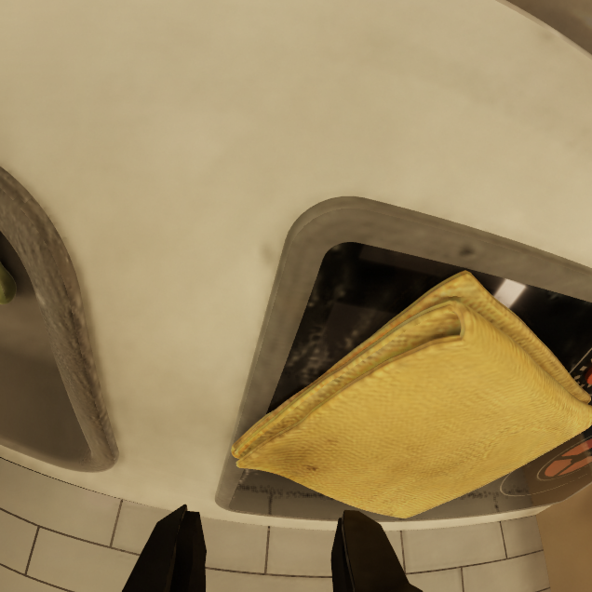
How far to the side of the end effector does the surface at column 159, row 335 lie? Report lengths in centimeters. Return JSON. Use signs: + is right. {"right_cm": -2.9}
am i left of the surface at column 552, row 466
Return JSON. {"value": true}
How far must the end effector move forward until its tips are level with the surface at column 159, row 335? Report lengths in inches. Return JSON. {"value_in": 1.0}
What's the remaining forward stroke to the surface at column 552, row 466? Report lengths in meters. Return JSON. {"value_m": 0.045}
